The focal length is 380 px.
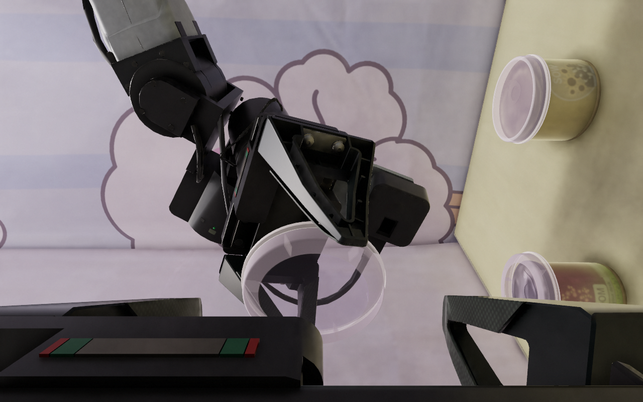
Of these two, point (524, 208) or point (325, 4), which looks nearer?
point (524, 208)

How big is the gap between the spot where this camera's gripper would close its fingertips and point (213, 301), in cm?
40.3

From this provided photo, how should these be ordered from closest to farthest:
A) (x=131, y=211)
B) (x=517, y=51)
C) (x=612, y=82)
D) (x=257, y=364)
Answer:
(x=257, y=364) → (x=612, y=82) → (x=517, y=51) → (x=131, y=211)

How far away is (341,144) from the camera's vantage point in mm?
211

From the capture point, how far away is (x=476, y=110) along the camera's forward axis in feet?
1.850

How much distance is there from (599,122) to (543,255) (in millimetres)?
149

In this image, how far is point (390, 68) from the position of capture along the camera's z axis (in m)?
0.527

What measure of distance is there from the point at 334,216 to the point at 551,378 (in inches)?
4.08

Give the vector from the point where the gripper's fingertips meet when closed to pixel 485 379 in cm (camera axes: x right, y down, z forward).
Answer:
(5.2, 1.2, -2.7)

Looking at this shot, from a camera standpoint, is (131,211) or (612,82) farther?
(131,211)

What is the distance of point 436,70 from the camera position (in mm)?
531

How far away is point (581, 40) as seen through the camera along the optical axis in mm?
351

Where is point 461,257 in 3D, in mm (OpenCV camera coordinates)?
(228, 92, 610)

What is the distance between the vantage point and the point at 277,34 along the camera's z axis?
19.93 inches

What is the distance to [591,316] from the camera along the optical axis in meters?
0.074

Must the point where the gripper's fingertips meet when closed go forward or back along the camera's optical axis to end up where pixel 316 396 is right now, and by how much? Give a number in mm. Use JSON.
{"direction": "back", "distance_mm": 99}

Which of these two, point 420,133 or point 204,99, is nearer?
point 204,99

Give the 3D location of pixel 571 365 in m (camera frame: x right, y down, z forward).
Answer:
(0.053, 0.035, 0.079)

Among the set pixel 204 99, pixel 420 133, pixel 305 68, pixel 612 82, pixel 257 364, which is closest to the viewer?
pixel 257 364

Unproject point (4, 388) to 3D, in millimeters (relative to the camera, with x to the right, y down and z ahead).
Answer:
(-44, 26, 53)

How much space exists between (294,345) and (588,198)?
14.63 inches

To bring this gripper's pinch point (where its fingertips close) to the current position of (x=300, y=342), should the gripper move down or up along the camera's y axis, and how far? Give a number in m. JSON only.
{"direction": "up", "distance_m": 0.023}

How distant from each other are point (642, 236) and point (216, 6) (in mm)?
514

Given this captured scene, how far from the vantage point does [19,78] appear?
21.02 inches

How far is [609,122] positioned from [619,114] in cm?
1.1

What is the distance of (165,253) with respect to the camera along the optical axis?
2.018ft

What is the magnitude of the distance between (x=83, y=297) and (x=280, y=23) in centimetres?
46.0
